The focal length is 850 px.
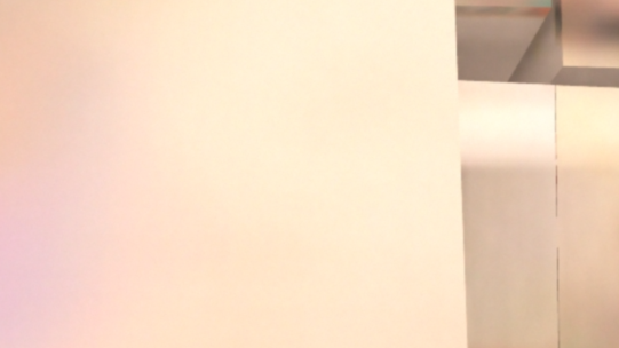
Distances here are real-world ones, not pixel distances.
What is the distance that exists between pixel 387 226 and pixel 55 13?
48 mm

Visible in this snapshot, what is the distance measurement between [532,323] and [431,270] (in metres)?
0.135

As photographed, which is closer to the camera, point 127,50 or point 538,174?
point 127,50

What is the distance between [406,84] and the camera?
10.0cm

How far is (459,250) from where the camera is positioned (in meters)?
0.095

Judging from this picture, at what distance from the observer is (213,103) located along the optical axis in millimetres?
100

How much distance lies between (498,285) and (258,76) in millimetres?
139

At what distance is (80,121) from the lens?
101mm

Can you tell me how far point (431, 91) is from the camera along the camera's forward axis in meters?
0.099

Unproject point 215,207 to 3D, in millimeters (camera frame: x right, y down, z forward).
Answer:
(-11, 4, 98)

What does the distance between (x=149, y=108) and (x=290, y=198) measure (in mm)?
20

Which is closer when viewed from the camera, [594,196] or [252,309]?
[252,309]

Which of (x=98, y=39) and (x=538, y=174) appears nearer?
(x=98, y=39)

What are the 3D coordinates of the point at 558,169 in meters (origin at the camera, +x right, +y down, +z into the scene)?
(0.068, -0.001, 0.228)

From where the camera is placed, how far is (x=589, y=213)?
225 mm

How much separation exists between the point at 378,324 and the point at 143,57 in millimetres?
42

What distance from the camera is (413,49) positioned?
0.100m

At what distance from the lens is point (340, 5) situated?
0.335 feet

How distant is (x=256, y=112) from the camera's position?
0.100m

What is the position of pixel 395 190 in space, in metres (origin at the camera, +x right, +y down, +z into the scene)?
(0.010, 0.002, 0.097)
